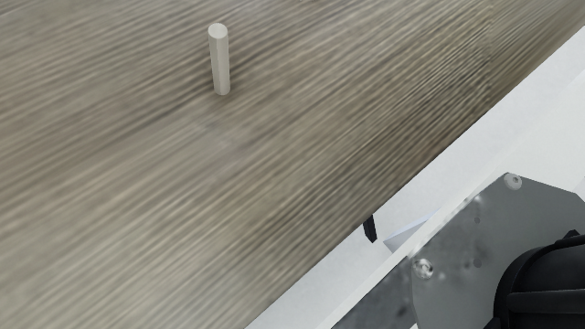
Please give distance of the surface at (395, 237) from the surface at (526, 266). (in inches) Answer in a sentence.
The direct distance between the surface at (395, 237) and the surface at (526, 266) works out to 27.2 inches.
Estimate the real-world distance between the surface at (527, 251) and the surface at (392, 247). (in inches) Answer in a sentence.
The 3D distance between the surface at (527, 251) and the surface at (392, 247) comes to 28.7 inches.
The surface at (497, 312) or the surface at (395, 237): which one is nearer the camera? Answer in a sentence.
Comparing how far the surface at (497, 312) and the surface at (395, 237) are from the camera, the nearer is the surface at (497, 312).
How far away does the surface at (392, 247) sit from the point where this was shot in inches? Answer in a sentence.
The surface at (392, 247) lies at roughly 35.5 inches from the camera.
Camera-to-surface at (526, 266) range in inches? Answer in a sentence.
The surface at (526, 266) is at a depth of 7.3 inches.
If you stretched a string from the surface at (546, 311) straight to the surface at (497, 312), how long would it be in inches? Answer in a sentence.
distance from the surface at (546, 311) to the surface at (497, 312) is roughly 1.2 inches
Compare the depth of the surface at (527, 251) and the surface at (525, 294); which is closer to the camera? Answer in a sentence.
The surface at (527, 251) and the surface at (525, 294) differ in depth, and the closer of them is the surface at (525, 294).
